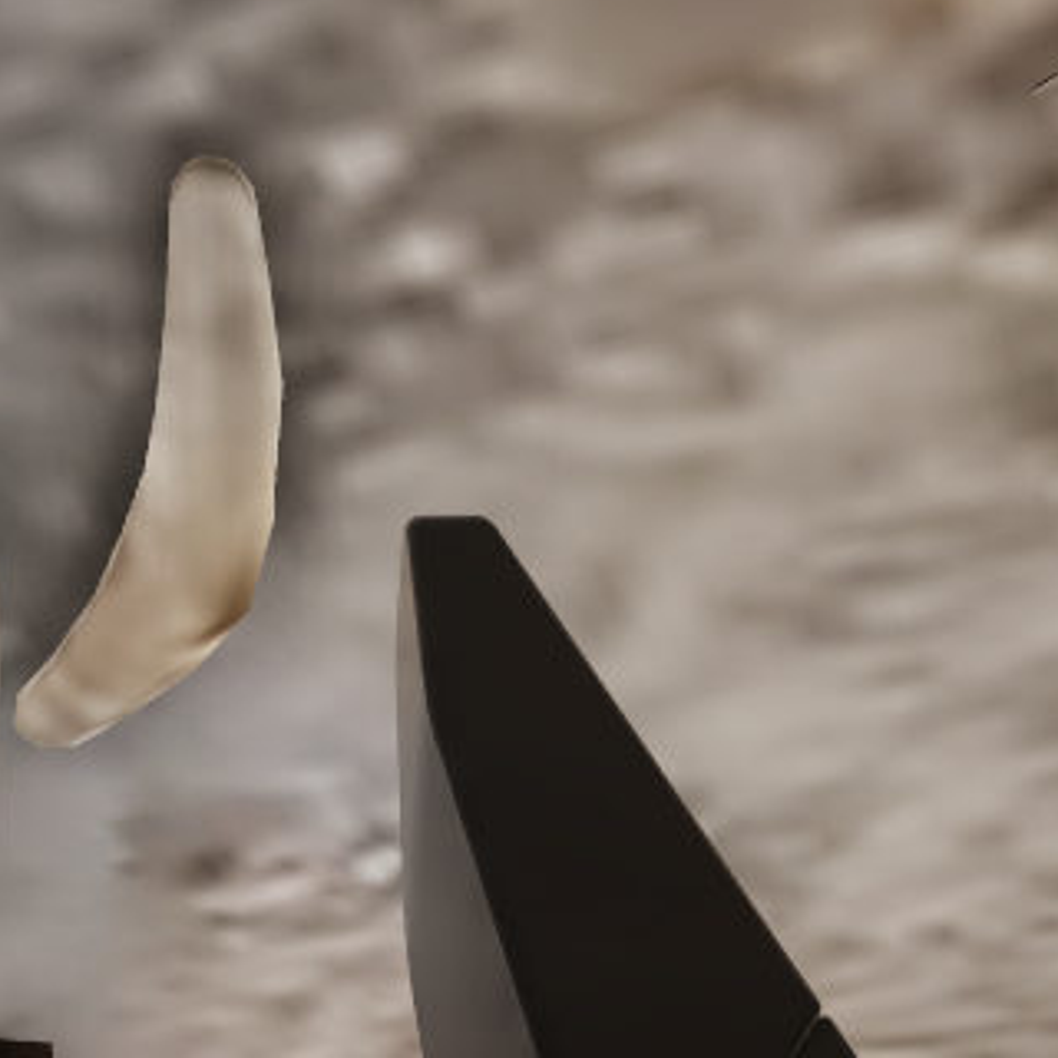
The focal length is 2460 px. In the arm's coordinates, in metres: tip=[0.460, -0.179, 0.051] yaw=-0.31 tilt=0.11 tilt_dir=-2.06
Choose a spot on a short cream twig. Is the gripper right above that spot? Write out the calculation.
Short cream twig: at (200, 441)
Where the gripper would land: (202, 420)
Gap right in the image ≈ 0.000 m
Gap up in the image ≈ -0.002 m
Image right, in the arm's axes = (cos(yaw), sin(yaw)) = (cos(-0.31), sin(-0.31)) = (0.952, -0.305)
Image up, in the arm's axes = (-sin(yaw), cos(yaw)) = (0.305, 0.952)
Move = gap right × image right + gap up × image up = 0.000 × (0.952, -0.305) + (-0.002) × (0.305, 0.952) = (-0.001, -0.002) m
New position = tip + move = (0.460, -0.179) + (-0.001, -0.002) = (0.459, -0.181) m
Distance to move = √((-0.001)² + (-0.002)²) = 0.002 m
Lined up (within 0.02 m)? 0.002 < 0.02, so yes
